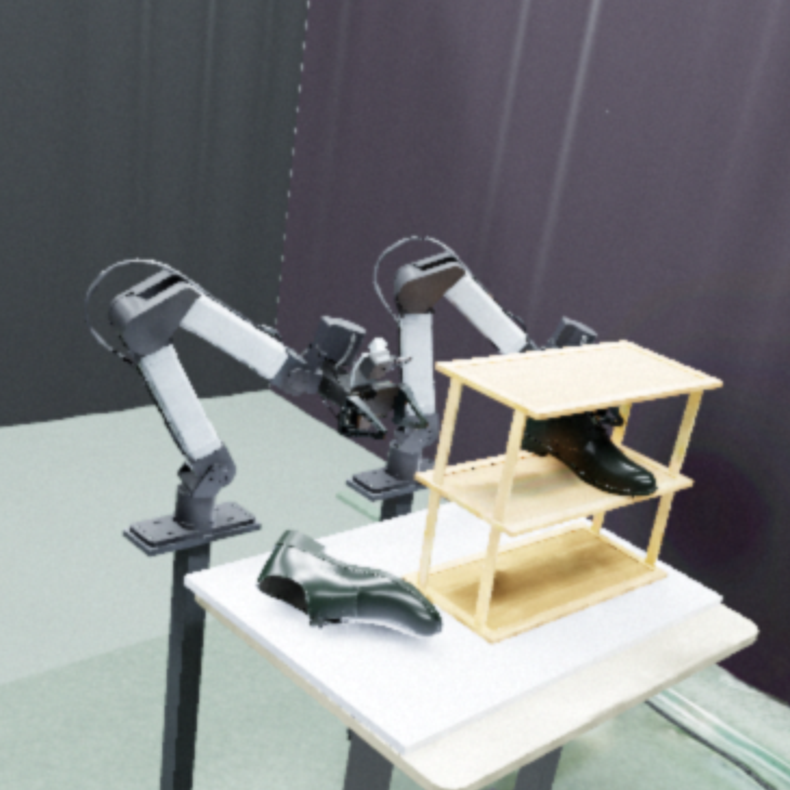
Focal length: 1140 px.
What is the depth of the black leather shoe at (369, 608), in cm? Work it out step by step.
True size: about 27.2 cm
Opposite edges: (266, 561), (430, 636)
Size in pixels = sqrt((430 - 266)^2 + (636 - 561)^2) = 180 px
Distance from the camera = focal length * true size / size in pixels = 1140 * 27.2 / 180 = 172.3 cm
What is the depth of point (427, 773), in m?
1.51
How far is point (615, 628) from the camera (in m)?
1.91
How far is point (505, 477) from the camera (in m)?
1.69
